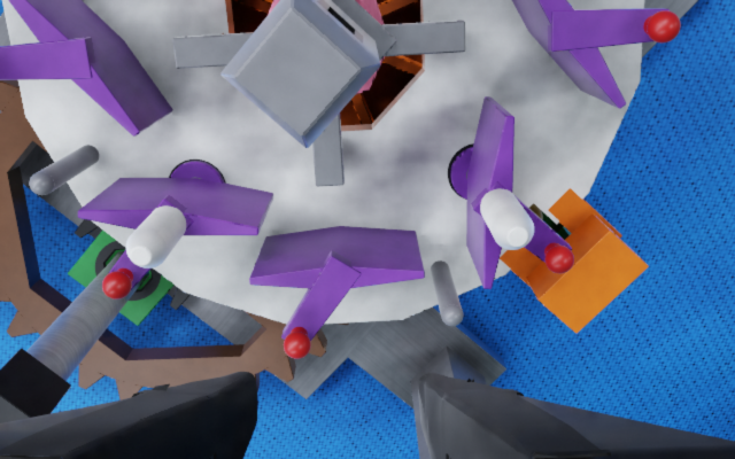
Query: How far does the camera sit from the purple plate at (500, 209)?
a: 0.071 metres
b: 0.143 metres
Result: b
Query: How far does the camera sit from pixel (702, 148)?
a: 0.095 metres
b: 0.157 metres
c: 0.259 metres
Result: c
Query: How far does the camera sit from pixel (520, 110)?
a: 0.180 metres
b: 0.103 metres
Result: a
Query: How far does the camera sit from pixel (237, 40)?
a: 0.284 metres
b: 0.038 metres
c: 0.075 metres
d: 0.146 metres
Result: d
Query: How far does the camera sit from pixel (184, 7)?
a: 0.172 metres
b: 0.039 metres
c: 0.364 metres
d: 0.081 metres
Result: a
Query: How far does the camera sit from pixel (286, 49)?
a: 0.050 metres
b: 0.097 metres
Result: b
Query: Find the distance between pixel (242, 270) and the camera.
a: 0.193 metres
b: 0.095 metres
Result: a
